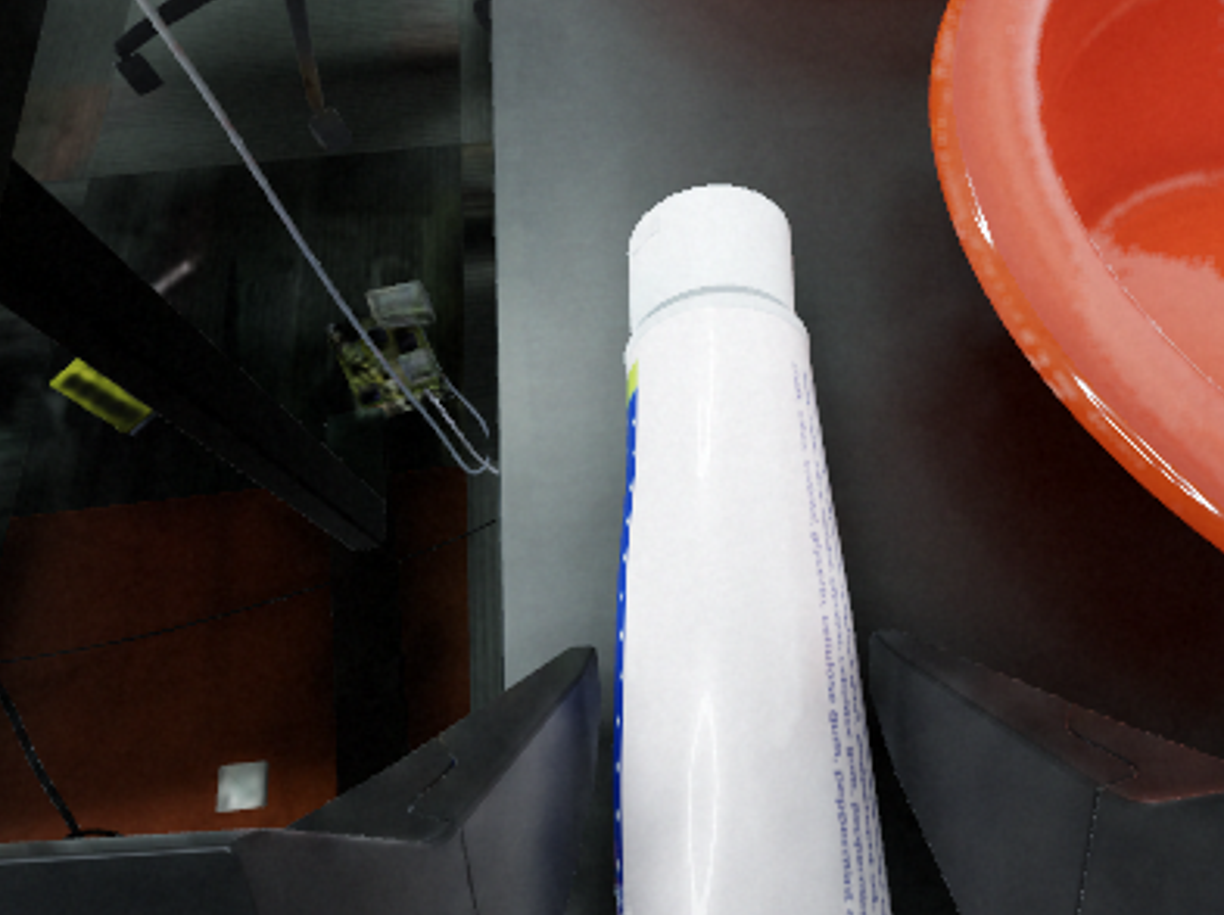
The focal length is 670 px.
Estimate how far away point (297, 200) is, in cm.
110.4
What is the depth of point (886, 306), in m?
0.147
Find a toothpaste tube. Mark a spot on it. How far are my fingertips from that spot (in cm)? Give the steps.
Where the fingertips would meet: at (733, 672), depth ~ 10.8 cm
Toothpaste tube: at (798, 863), depth ~ 7.9 cm
Forward = object depth - fingertip depth = 7.9 - 10.8 = -2.9 cm
Right of the fingertips ~ 0.6 cm
Down from the fingertips ~ 1.7 cm
Distance = sqrt(forward**2 + right**2 + down**2) = sqrt((-2.9)**2 + 0.6**2 + 1.7**2) = 3.4 cm
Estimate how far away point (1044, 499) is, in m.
0.131
